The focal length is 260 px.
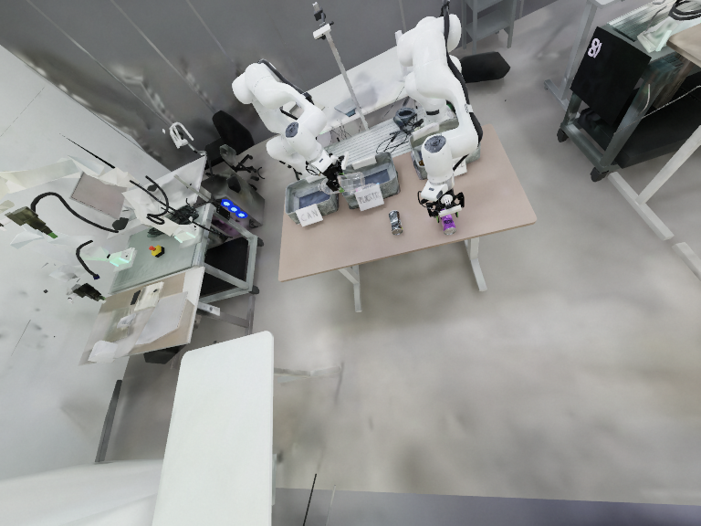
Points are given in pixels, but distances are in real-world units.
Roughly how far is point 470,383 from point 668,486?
85.9 centimetres

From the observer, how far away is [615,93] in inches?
54.96

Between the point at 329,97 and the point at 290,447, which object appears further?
the point at 329,97

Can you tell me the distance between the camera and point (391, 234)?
1223 millimetres

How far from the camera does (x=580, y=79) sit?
161.2 centimetres

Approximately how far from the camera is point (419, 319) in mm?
1882

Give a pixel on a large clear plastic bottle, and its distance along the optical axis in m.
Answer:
(347,180), 1.163 m

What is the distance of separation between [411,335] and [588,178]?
169.6 centimetres

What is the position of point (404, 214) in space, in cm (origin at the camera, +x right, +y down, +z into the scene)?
(26.2, -23.6, 124.0)

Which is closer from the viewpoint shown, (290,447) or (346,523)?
(346,523)

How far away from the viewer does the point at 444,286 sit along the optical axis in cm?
191.0

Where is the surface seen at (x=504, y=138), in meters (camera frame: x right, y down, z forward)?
(1.342, -1.087, 2.239)

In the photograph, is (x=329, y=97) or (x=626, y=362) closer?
(x=626, y=362)

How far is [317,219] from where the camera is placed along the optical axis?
1.40 meters

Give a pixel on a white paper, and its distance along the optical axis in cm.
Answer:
(310, 214), 138.1 cm

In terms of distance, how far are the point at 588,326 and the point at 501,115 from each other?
6.296 ft

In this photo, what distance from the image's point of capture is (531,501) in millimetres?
1302

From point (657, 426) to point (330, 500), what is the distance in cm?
180.2

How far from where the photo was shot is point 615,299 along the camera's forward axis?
1505 mm
